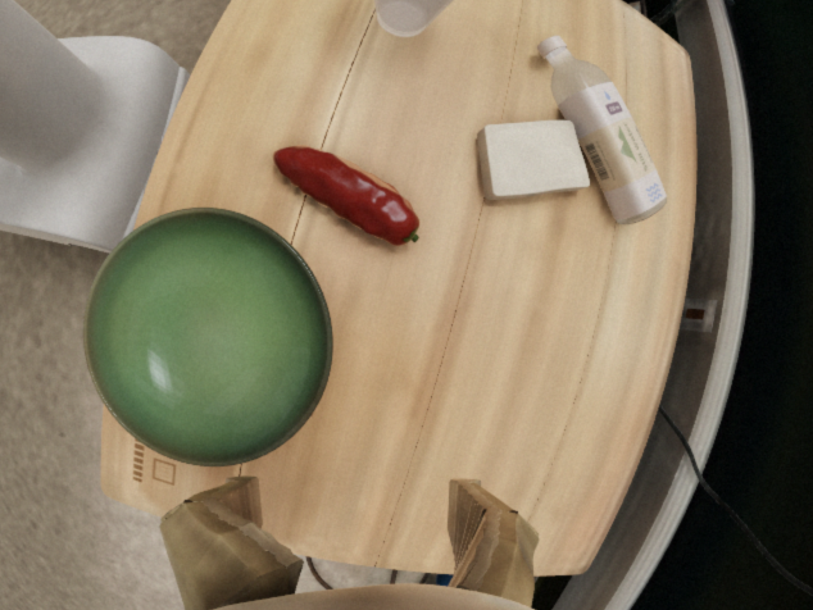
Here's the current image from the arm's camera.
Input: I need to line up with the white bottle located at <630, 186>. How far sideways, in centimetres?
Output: Best guess: 27.1 cm right.
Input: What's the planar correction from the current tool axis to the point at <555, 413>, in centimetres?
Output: Shift 21.0 cm right and 1.3 cm down.
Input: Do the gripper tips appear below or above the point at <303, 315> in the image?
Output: The gripper tips appear below the point at <303, 315> in the image.
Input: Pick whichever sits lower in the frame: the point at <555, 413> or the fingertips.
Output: In the frame, the fingertips appear lower than the point at <555, 413>.
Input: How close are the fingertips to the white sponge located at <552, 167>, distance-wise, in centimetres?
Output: About 33.6 cm.
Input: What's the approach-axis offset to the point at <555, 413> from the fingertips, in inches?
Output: Around 7.8 in forward.
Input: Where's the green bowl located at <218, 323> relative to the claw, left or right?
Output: Left, that's it.
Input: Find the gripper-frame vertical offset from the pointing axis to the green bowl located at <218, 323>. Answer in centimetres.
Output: Move the gripper 8.1 cm up.
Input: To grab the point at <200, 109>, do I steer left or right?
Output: Left, judging by the image.
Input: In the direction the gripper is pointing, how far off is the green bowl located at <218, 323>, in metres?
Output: 0.151 m ahead.
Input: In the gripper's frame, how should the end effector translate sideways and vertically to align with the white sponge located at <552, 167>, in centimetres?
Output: Go 18.7 cm right and 23.1 cm up.
